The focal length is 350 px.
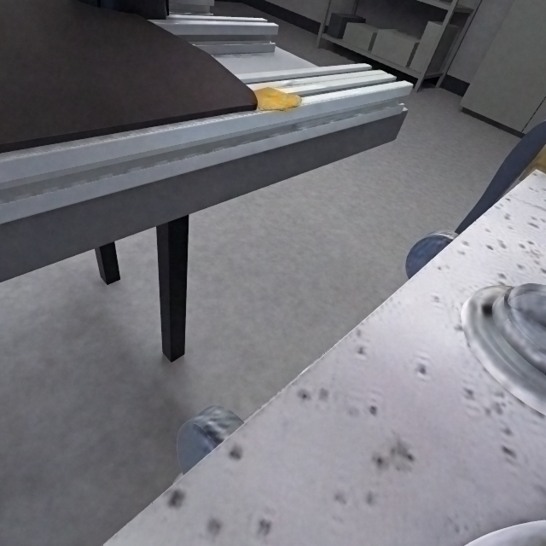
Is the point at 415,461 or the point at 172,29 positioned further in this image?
the point at 172,29

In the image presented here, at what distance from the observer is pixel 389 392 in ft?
0.32

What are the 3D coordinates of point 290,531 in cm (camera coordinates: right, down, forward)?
(0.4, 5.2, 7.2)

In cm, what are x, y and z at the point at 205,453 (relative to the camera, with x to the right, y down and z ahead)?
(-2.4, 6.3, 12.4)

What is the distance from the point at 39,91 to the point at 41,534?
2.138 ft

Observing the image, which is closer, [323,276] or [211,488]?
[211,488]

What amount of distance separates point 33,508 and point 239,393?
367 mm

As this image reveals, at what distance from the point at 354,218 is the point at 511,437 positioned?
4.027 feet

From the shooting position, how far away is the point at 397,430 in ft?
0.30

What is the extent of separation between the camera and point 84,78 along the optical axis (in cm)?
13.5

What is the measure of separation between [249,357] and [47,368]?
1.317 feet

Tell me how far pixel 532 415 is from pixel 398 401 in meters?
0.04

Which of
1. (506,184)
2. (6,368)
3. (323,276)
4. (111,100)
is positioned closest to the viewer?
(111,100)

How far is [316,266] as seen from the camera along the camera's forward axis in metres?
1.05

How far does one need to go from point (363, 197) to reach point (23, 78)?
53.84 inches

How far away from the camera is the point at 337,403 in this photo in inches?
3.68

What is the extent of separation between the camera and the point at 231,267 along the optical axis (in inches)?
38.73

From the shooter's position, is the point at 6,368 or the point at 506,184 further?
the point at 6,368

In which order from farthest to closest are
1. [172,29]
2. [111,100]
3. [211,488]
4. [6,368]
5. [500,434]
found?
[6,368]
[172,29]
[111,100]
[500,434]
[211,488]

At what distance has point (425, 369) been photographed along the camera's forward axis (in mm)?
107

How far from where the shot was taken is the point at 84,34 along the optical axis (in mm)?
172

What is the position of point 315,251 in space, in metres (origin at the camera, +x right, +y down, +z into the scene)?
(0.132, -0.068, 1.104)

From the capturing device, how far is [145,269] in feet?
3.02
